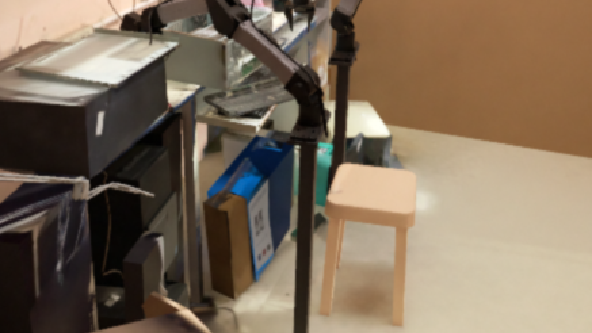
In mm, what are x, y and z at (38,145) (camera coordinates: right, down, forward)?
(-598, -48, 1597)

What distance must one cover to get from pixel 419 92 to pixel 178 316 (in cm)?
236.4

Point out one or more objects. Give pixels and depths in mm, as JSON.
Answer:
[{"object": "silver side panel", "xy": [99, 60], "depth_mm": 1763}, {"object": "peach stool", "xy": [352, 183], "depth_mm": 2322}, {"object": "brown box", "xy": [218, 213], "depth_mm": 2317}]

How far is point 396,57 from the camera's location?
11.778 feet

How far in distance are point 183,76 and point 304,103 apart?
49.8 cm

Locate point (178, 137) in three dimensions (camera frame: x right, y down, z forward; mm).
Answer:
(-355, -88, 2095)

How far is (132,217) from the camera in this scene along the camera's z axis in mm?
1836

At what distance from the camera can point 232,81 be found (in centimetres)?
212.1

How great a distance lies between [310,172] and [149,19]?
611 mm

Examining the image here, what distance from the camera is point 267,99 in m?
2.201

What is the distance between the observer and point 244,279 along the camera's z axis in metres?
2.487

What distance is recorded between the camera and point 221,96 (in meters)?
2.211

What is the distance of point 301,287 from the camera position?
2118mm

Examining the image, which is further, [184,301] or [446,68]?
[446,68]

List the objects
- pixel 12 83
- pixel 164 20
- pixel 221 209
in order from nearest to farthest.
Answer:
pixel 12 83
pixel 164 20
pixel 221 209

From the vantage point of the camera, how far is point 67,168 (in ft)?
5.274

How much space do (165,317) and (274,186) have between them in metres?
1.105

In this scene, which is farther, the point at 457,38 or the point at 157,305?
the point at 457,38
